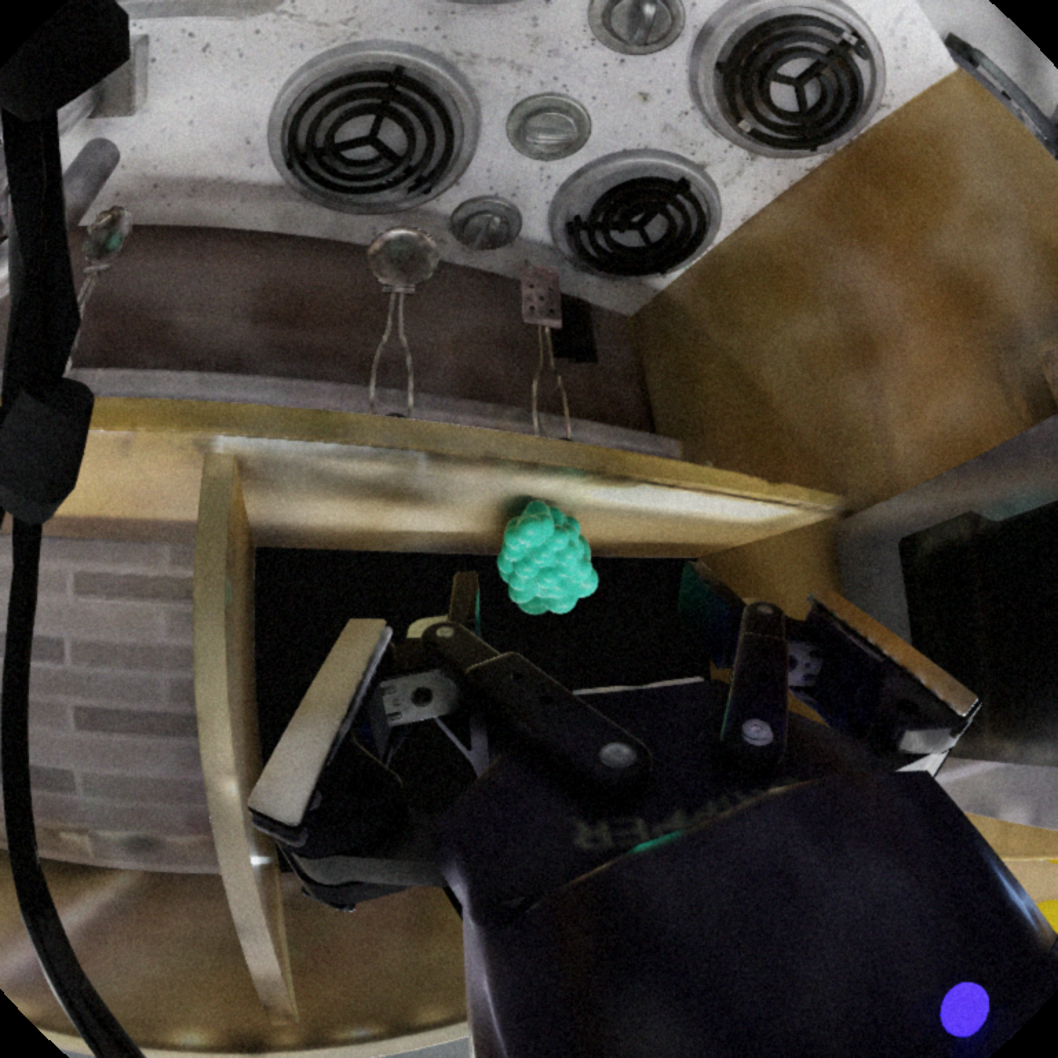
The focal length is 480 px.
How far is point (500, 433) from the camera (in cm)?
13.9
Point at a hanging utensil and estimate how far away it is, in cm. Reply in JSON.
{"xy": [117, 225], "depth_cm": 17.0}
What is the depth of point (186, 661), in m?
0.18
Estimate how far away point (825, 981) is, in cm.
1.9
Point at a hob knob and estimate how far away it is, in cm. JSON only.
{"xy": [646, 15], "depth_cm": 13.8}
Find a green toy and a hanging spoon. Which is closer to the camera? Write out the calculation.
Green toy: pixel (539, 571), depth ≈ 18.7 cm
Hanging spoon: pixel (400, 252), depth ≈ 25.8 cm
Compare the depths: 18.7 < 25.8
Closer: green toy
